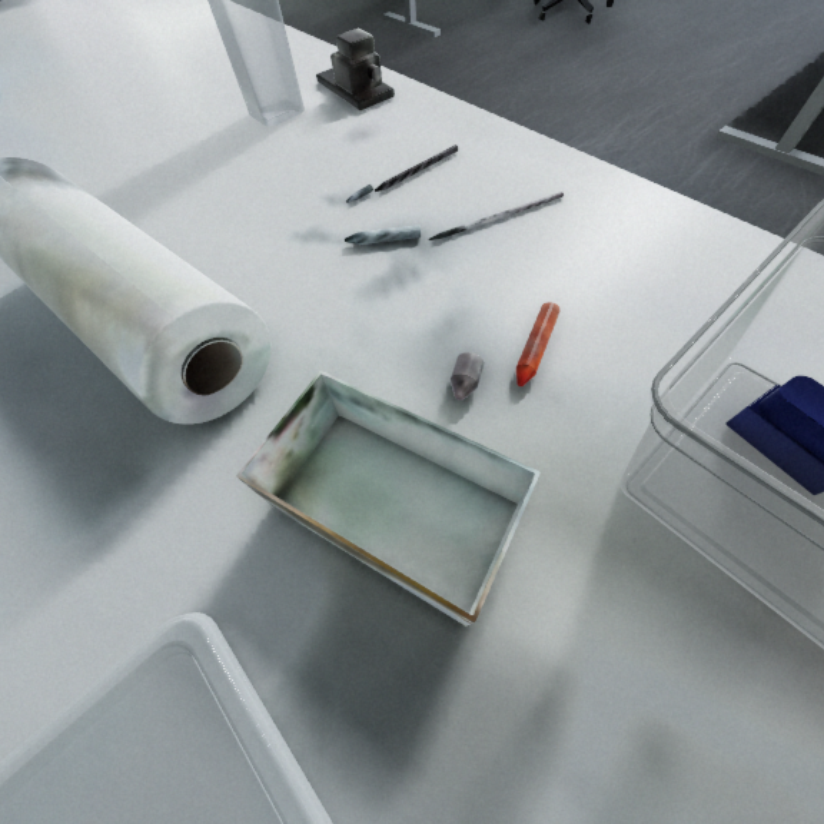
Q1. The small open carton — how wide is it in reality?
A1. 8.7 centimeters

Q2. What's the 3D distance the dark blue block located at x=814, y=419 to the paper roll located at x=190, y=326?
A2. 37.7 centimeters

Q3. Please report the distance between the lens and the dark blue block located at x=814, y=419.
A3. 23.2 centimeters

